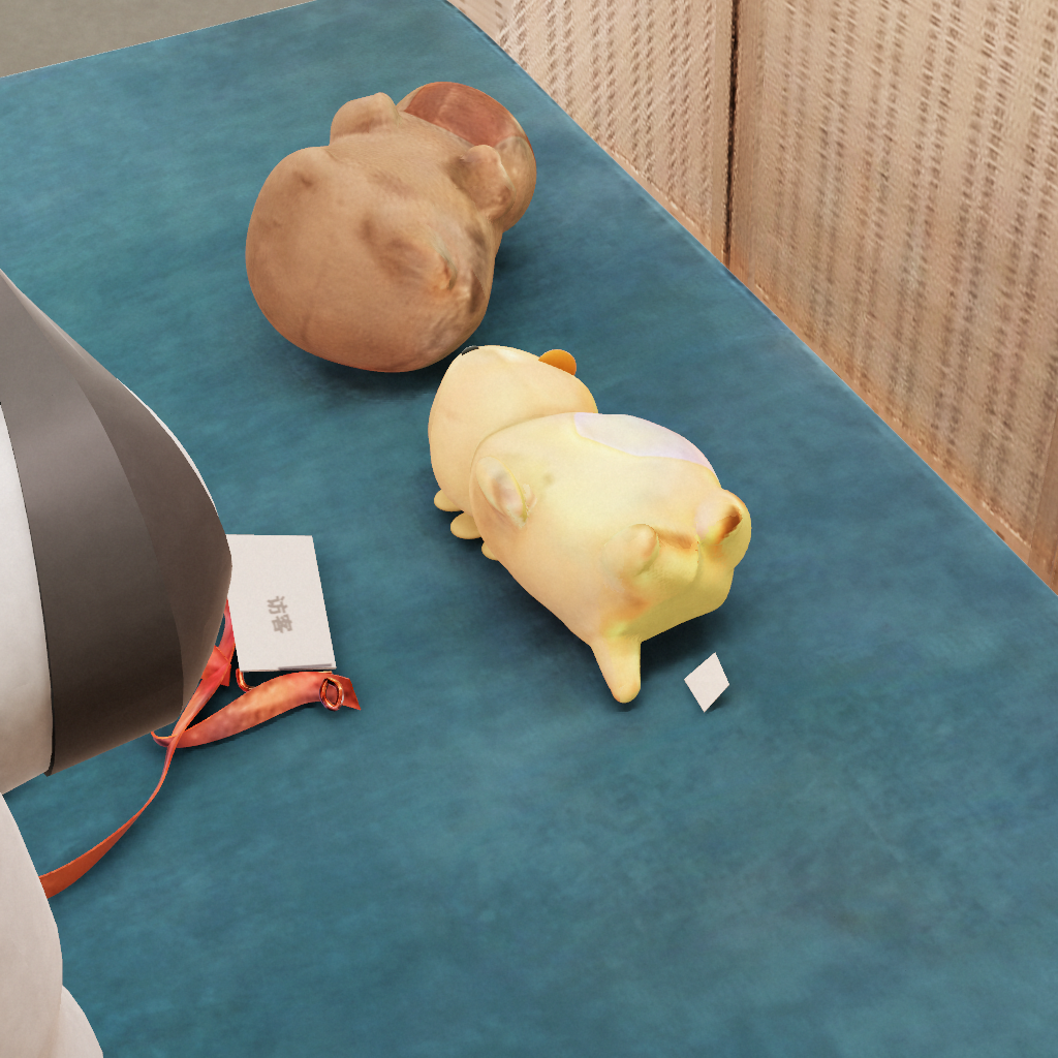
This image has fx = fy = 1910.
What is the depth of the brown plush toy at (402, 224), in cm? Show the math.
Actual size ≈ 13.8 cm
Edge pixels: (270, 171), (494, 262)
Size in pixels = √((494 - 270)² + (262 - 171)²) = 242 px
Distance from the camera = focal length · actual size / size in pixels = 1910 · 13.8 / 242 = 108.9 cm
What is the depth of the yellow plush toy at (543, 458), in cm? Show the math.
Actual size ≈ 18.2 cm
Edge pixels: (450, 364), (698, 615)
Size in pixels = √((698 - 450)² + (615 - 364)²) = 353 px
Distance from the camera = focal length · actual size / size in pixels = 1910 · 18.2 / 353 = 98.5 cm
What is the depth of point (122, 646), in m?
0.423
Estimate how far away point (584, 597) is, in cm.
90.6
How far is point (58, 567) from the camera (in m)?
0.412
